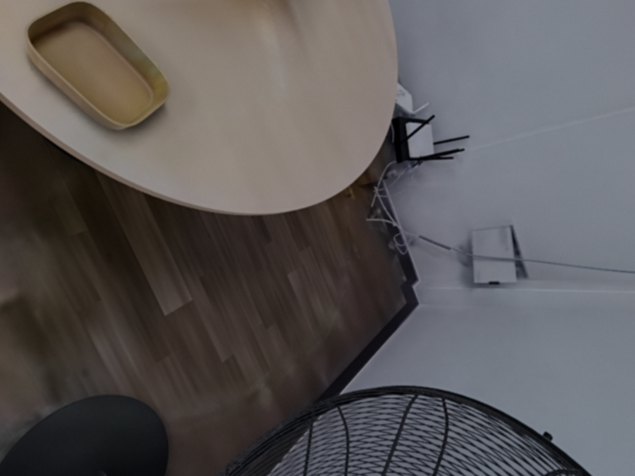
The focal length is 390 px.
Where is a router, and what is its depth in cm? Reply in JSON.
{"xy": [399, 140], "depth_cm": 171.7}
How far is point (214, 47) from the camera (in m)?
0.733
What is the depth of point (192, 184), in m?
0.665
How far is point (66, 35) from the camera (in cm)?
56.2
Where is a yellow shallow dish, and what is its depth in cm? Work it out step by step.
Pixel: (96, 57)
Endpoints: (65, 93), (126, 32)
Apparent span = √((126 - 65)² + (93 - 32)²) = 86 px
Actual span ≈ 12.4 cm
Depth = focal length · actual span / apparent span = 390 · 12.4 / 86 = 56.2 cm
